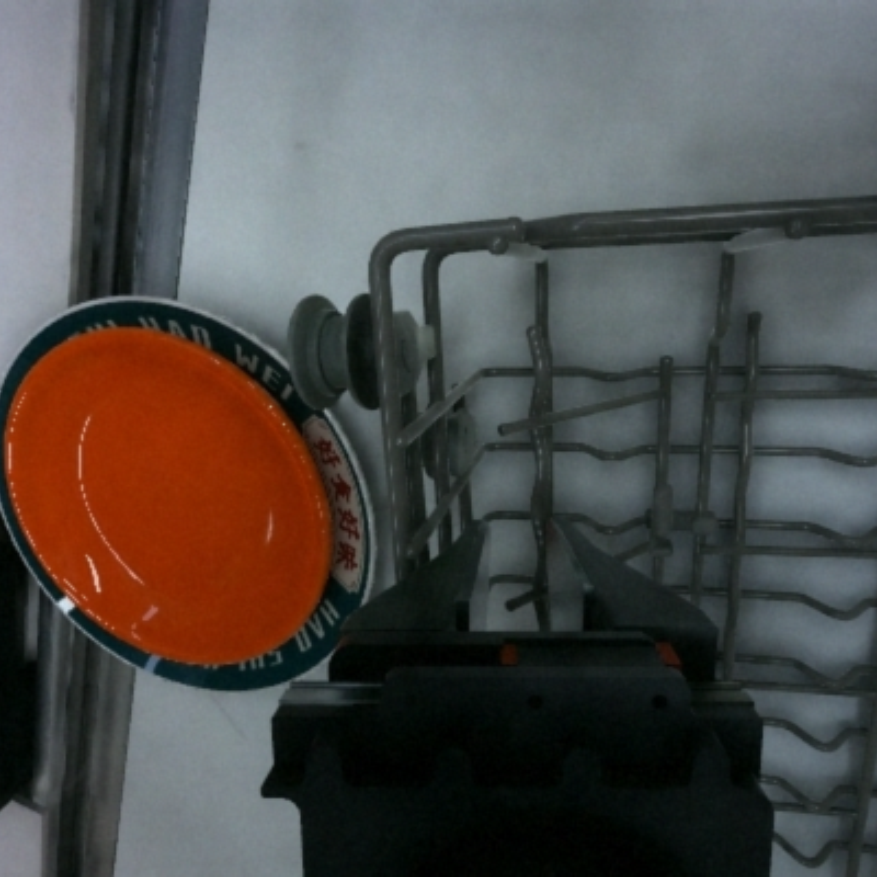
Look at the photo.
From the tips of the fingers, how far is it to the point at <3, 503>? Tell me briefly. It's 9.7 inches.
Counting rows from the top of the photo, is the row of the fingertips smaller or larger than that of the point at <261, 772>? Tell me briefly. The row number is smaller for the fingertips.
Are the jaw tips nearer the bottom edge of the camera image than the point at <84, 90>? Yes.
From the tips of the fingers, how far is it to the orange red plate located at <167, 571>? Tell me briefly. It's 7.2 inches.
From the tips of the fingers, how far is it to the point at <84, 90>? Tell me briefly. It's 9.3 inches.
